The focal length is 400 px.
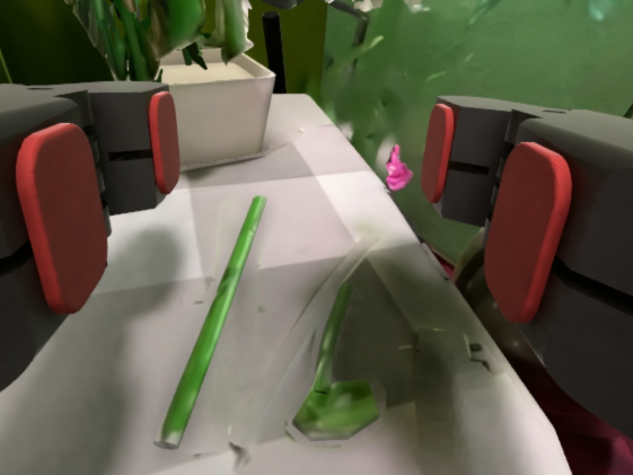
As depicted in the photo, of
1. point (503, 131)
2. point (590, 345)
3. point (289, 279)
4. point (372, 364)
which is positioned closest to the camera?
point (590, 345)

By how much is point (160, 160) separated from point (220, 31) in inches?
5.00

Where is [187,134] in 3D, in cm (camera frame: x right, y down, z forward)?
(-8.1, -6.5, 24.8)

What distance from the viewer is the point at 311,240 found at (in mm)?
213

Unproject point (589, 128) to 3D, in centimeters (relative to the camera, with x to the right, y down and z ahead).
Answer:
(5.5, -2.2, 7.9)

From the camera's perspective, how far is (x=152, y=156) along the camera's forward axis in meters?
0.131

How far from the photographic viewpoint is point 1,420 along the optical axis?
13.1 cm

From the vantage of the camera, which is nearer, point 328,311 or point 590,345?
point 590,345

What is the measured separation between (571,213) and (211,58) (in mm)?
283

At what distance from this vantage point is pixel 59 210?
2.76 inches

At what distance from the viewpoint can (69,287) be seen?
74 mm

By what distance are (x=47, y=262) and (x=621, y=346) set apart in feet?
0.302

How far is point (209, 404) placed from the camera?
140 millimetres

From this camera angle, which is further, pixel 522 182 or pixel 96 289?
pixel 96 289

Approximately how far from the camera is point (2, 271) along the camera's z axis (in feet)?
0.202

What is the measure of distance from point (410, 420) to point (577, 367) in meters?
0.087

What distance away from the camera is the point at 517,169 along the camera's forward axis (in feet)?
0.268

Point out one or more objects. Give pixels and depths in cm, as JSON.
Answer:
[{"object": "pink flowers", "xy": [403, 175], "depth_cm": 53.8}]
